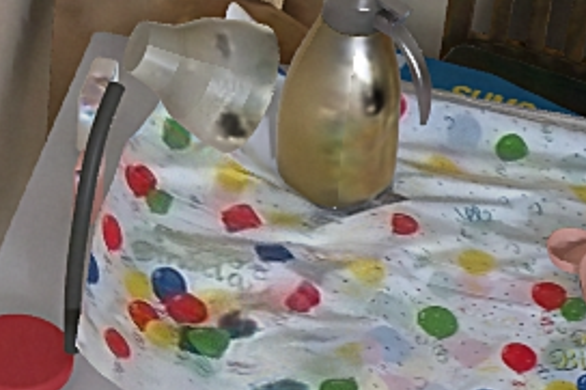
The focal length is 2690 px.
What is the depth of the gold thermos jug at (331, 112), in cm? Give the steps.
Actual size ≈ 17.4 cm
Edges: (278, 107), (426, 123)
Apparent size = √((426 - 278)² + (123 - 107)²) = 149 px
Depth = focal length · actual size / apparent size = 2690 · 17.4 / 149 = 314.1 cm
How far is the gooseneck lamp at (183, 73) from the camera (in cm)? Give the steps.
Actual size ≈ 15.5 cm
Edges: (122, 58), (271, 95)
Apparent size = √((271 - 122)² + (95 - 58)²) = 154 px
Depth = focal length · actual size / apparent size = 2690 · 15.5 / 154 = 270.7 cm
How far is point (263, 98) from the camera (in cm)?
272.7
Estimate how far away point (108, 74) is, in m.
3.169
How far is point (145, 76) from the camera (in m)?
2.726
